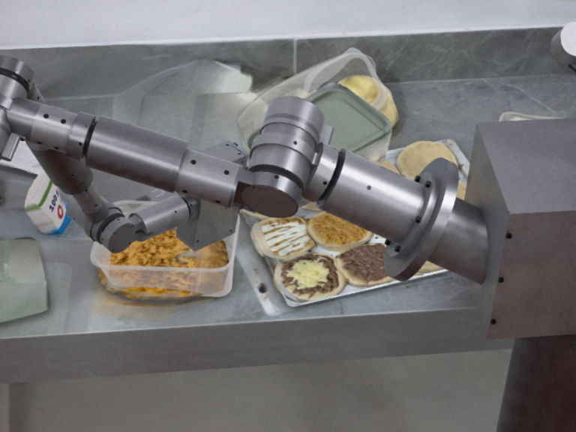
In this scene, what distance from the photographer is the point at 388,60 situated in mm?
2955

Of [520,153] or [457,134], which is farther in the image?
[457,134]

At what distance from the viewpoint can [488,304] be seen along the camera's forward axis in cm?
204.5

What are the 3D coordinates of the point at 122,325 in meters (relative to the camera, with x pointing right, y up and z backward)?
(-0.256, -0.170, -2.489)

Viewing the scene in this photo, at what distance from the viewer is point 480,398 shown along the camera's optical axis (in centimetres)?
311.1

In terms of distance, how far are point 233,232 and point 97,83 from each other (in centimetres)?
58.5

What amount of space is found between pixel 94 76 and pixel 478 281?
1069 mm

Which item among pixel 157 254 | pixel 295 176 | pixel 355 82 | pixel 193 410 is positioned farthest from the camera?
pixel 193 410

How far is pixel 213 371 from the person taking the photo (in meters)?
3.133

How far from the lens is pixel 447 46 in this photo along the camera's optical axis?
295.2cm

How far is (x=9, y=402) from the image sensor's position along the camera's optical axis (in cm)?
303.7

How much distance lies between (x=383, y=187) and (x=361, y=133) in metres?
0.538

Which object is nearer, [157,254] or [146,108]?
[157,254]

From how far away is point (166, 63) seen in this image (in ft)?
9.491

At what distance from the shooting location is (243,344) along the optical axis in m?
2.538

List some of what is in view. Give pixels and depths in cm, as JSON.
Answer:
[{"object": "silver baking tray", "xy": [268, 252], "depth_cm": 261.6}]

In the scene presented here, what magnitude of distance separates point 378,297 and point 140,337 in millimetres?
383

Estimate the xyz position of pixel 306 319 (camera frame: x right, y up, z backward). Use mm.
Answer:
(29, -163, -2520)
